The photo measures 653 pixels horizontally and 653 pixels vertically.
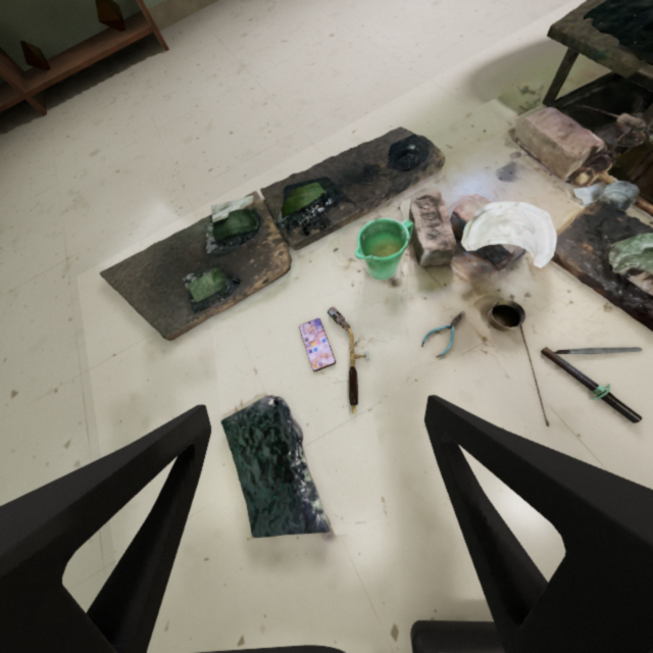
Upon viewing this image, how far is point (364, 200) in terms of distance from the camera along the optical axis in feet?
3.24

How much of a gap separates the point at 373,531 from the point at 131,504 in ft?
2.25

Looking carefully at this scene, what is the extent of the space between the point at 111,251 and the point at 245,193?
0.65m

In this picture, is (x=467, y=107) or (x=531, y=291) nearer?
(x=531, y=291)

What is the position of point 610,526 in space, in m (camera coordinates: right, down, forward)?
(0.046, 0.033, 0.044)

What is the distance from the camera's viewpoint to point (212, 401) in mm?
853

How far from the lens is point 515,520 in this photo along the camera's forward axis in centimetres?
61.5

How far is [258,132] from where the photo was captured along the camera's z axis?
133.1 centimetres

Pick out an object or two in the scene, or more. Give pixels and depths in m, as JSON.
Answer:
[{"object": "brick", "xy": [563, 151], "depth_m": 0.874}, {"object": "dark work board", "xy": [587, 237], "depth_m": 0.791}, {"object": "white mold shell", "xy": [503, 216], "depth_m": 0.775}]

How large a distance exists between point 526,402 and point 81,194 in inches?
83.11

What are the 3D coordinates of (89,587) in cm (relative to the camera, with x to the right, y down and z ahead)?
(-62.9, 69.1, 72.1)

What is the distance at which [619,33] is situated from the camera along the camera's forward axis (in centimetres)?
77.5

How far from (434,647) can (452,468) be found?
683 millimetres

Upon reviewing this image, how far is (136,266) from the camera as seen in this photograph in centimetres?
108.5

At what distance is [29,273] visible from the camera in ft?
4.08

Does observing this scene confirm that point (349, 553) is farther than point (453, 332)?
No

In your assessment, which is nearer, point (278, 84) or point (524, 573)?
point (524, 573)

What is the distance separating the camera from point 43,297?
1.17m
